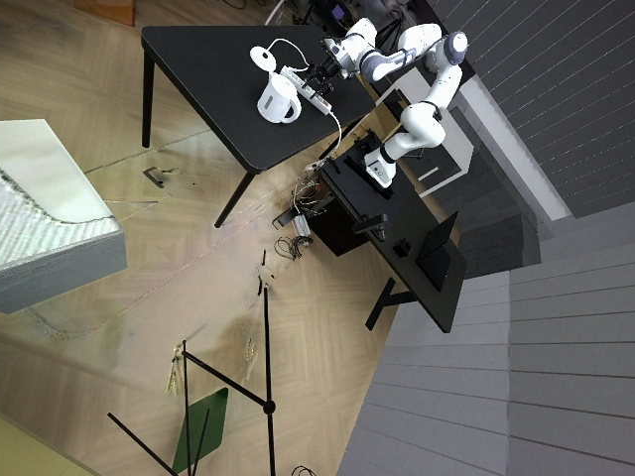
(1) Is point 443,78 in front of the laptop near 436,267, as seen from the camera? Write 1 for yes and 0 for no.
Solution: 1
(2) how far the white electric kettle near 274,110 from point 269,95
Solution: 0.062 m
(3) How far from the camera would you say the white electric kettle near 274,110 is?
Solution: 1.122 m
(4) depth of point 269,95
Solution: 1.081 m
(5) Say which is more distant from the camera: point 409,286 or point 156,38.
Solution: point 409,286
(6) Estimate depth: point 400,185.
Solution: 1.643 m
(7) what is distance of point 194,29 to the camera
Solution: 1.116 m
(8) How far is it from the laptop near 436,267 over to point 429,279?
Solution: 0.116 m
